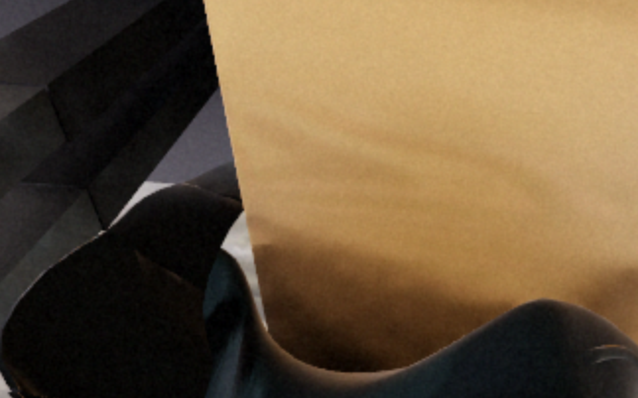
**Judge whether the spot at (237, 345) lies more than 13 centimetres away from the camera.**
yep

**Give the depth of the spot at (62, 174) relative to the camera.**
50.8 centimetres

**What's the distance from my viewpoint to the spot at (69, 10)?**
55.1 centimetres

